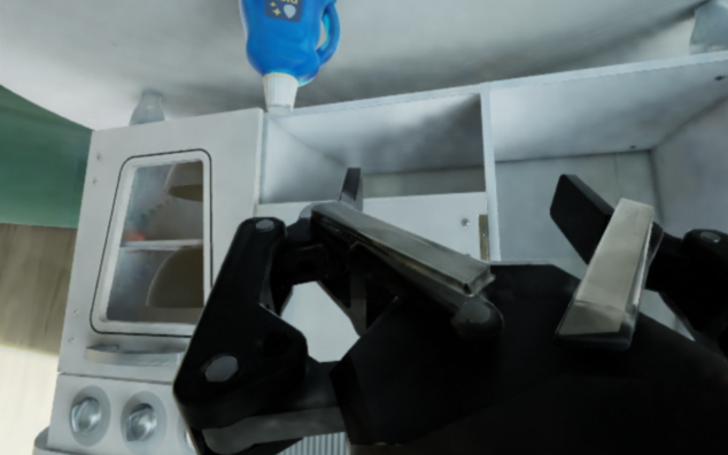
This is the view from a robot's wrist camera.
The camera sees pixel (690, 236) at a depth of 10.3 centimetres.
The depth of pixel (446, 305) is 7.6 centimetres.
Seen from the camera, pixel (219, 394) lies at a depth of 6.8 centimetres.
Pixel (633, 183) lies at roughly 50.5 centimetres from the camera.
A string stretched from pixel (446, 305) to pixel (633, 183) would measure 59.0 centimetres.
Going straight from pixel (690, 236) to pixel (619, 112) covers 35.2 centimetres.
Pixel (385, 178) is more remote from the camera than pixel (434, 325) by 58.0 centimetres.
